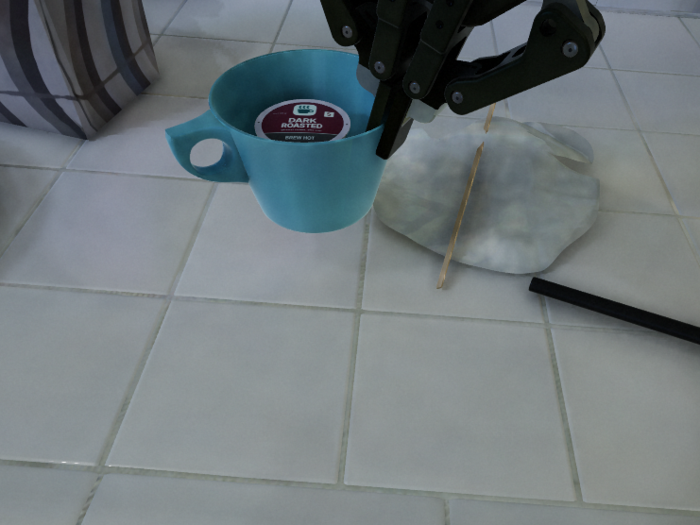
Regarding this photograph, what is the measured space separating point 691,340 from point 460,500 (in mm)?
164

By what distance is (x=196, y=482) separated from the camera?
25.0cm

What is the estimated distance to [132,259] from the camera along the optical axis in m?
0.350

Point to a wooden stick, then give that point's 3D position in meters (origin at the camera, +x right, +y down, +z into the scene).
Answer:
(457, 223), at (0.069, -0.025, 0.349)

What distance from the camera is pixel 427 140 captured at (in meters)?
0.403

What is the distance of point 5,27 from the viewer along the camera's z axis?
0.387m

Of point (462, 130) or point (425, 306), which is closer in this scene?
point (425, 306)

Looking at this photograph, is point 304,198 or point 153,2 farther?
point 153,2

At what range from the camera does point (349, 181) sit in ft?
0.887

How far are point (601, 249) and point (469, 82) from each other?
198 mm

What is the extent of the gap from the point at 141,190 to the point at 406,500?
0.280 m

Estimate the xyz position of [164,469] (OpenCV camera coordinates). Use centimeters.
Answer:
(-8.6, 9.7, 25.5)

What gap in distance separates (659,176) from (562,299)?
178 mm

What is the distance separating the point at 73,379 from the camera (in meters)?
0.289

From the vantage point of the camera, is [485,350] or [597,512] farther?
[485,350]

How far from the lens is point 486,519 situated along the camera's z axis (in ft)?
0.774

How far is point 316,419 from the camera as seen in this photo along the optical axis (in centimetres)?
27.2

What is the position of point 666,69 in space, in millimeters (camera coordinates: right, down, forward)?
(318, -193, 541)
